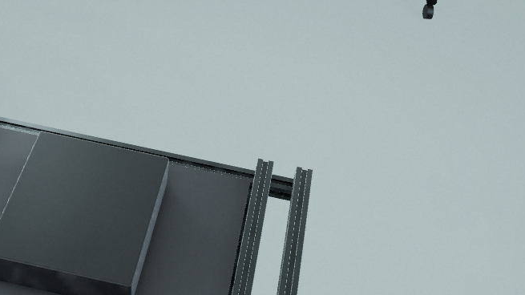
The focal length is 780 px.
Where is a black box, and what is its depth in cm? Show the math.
Pixel: (74, 220)
Endpoints: (58, 294), (92, 141)
Apparent size = √((92 − 58)² + (294 − 141)²) = 157 px
Real size ≈ 26.8 cm
Distance from the camera = focal length × real size / apparent size = 780 × 26.8 / 157 = 133.1 cm
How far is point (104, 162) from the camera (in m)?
1.32
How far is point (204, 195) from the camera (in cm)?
138.5
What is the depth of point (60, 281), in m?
1.20
